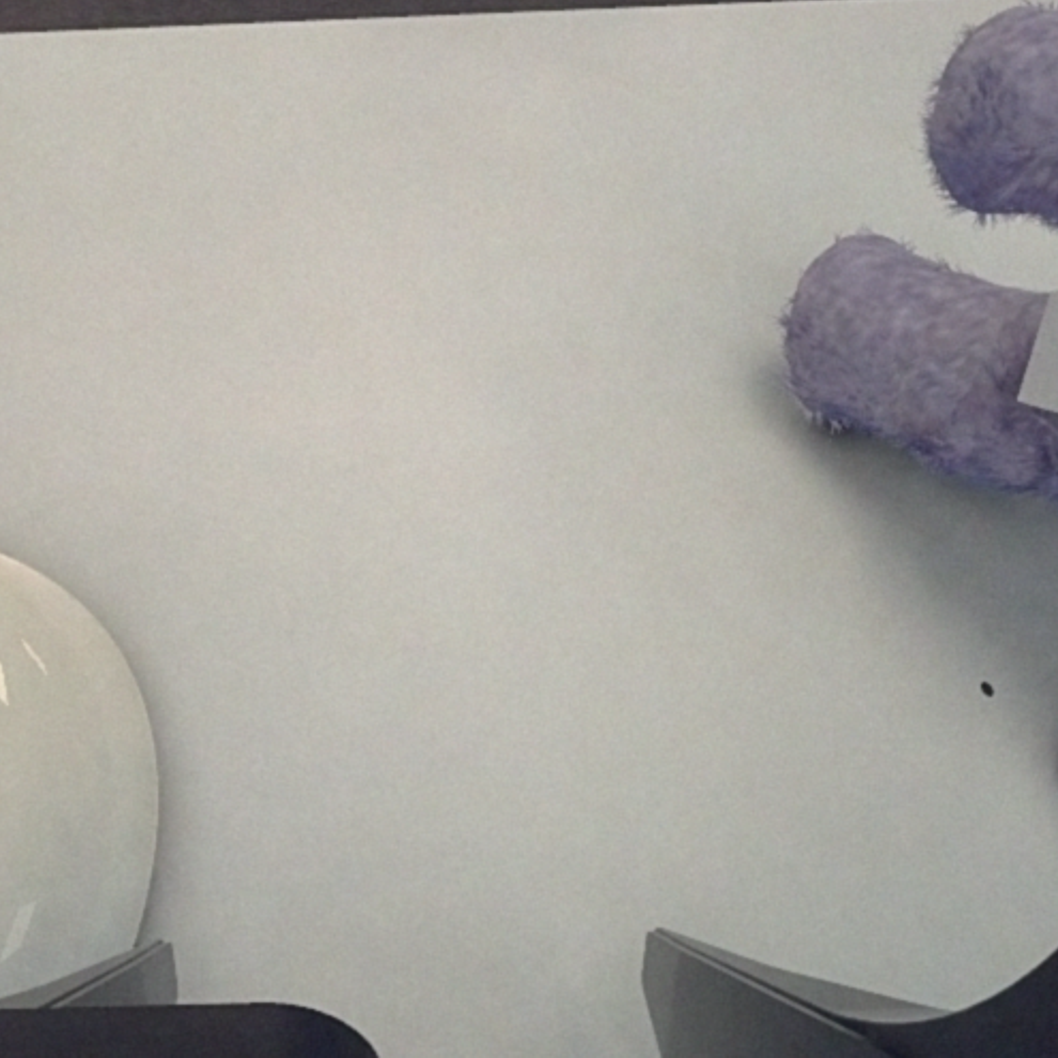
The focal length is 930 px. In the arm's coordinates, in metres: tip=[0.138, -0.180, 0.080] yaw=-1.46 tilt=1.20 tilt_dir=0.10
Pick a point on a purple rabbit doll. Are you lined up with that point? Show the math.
Purple rabbit doll: at (950, 381)
Spot straight below the gripper: (404, 1028)
Error right in the picture: about 0.137 m
Error up in the picture: about 0.126 m
Picture right, in the arm's axes = (cos(yaw), sin(yaw)) = (cos(-1.46), sin(-1.46)) = (0.111, -0.994)
Picture up, in the arm's axes = (-sin(yaw), cos(yaw)) = (0.994, 0.111)
Move = error right * picture right + error up * picture up = 0.137 * (0.111, -0.994) + 0.126 * (0.994, 0.111) = (0.140, -0.122) m
Target = tip + move = (0.138, -0.180) + (0.140, -0.122) = (0.278, -0.302) m
Distance to move = sqrt(0.140^2 + (-0.122)^2) = 0.186 m
Lined up (within 0.02 m)? 0.186 >= 0.02, so no
